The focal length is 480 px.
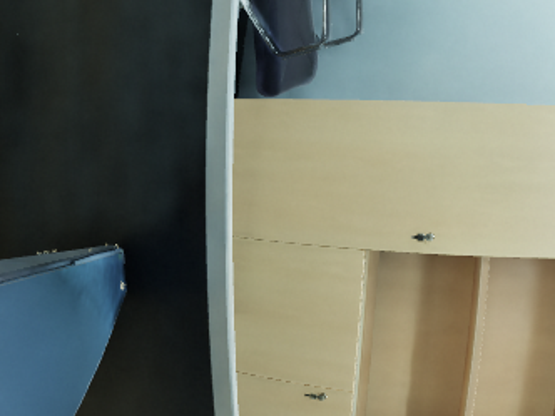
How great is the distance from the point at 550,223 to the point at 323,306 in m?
0.770

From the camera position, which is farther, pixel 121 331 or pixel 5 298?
pixel 121 331

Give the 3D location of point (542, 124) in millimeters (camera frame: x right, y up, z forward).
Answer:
(824, 244, 1311)

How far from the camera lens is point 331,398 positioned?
152.0 centimetres

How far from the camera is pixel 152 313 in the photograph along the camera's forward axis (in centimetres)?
9.1

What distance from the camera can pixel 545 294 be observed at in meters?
1.637

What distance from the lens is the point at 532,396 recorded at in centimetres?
163.5

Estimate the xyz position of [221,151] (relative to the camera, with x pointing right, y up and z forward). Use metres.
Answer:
(-0.010, 0.010, 0.084)

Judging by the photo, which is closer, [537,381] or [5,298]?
[5,298]

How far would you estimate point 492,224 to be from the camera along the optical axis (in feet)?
4.471

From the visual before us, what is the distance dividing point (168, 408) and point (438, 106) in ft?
4.862

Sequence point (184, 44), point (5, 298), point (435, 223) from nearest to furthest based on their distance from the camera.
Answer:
1. point (5, 298)
2. point (184, 44)
3. point (435, 223)

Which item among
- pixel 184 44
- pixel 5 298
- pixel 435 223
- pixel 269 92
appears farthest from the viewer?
pixel 269 92

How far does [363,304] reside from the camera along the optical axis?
1.593 m

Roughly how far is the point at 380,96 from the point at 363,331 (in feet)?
3.179

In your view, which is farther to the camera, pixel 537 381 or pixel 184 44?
pixel 537 381

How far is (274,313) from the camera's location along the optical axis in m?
1.597

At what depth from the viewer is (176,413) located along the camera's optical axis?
95 millimetres

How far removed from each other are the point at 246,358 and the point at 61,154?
1632mm

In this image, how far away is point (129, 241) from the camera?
3.53 inches

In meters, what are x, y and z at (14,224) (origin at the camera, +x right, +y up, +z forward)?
(-0.058, -0.005, 0.094)

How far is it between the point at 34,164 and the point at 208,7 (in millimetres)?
48

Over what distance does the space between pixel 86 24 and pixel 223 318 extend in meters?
0.063
